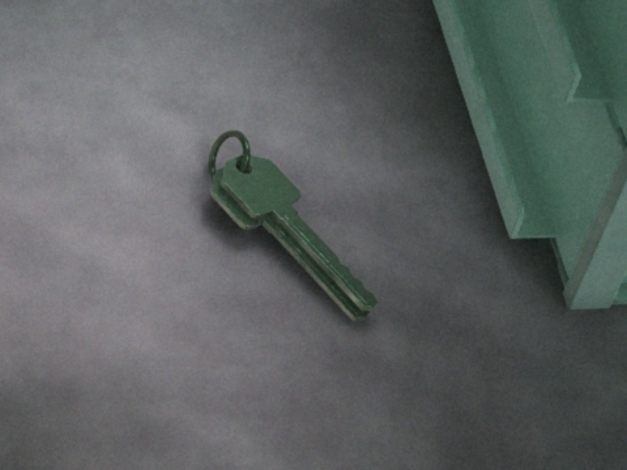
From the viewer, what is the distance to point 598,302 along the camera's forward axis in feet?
2.291

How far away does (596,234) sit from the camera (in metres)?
0.678

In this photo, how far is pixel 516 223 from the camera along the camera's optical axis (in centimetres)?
70.3

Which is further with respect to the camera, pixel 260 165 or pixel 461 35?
pixel 461 35

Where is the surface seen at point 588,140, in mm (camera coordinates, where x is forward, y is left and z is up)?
(687, -77, 26)

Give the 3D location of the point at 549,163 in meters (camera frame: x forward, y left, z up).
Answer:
(0.715, -0.069, 0.021)

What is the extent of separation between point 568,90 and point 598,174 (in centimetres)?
3.0

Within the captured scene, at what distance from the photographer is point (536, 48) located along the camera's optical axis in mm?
723

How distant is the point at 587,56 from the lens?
67.8cm

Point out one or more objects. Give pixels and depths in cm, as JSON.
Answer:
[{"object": "keys", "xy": [269, 192], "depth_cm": 69.1}]

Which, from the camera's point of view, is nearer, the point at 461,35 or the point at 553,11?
the point at 553,11

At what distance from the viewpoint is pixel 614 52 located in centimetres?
66.8

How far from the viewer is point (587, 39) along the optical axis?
2.240 ft

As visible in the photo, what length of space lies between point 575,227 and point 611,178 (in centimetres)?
3.0

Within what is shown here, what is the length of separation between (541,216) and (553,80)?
0.130ft

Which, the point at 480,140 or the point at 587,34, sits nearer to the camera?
the point at 587,34

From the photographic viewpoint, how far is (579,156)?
693mm

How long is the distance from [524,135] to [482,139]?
0.047 ft
